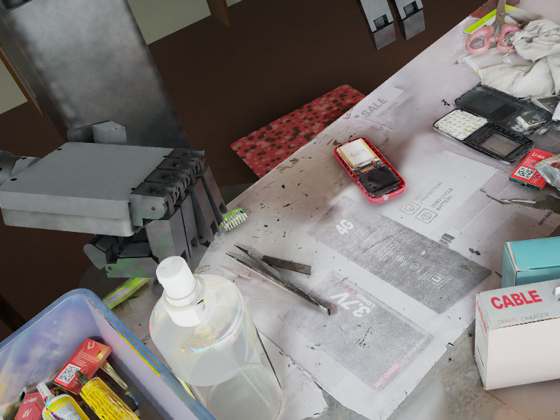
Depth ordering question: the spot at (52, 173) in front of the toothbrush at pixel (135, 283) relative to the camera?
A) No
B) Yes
B
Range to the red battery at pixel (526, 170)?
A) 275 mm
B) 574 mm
B
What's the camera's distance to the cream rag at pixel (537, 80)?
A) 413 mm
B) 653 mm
B
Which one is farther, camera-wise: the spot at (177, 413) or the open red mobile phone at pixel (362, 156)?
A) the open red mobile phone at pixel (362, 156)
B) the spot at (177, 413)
A
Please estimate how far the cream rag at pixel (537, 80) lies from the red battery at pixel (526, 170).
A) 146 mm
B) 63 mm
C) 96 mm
A
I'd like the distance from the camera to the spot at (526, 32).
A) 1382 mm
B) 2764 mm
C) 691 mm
C
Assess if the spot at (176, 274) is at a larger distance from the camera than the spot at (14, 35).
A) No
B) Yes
A
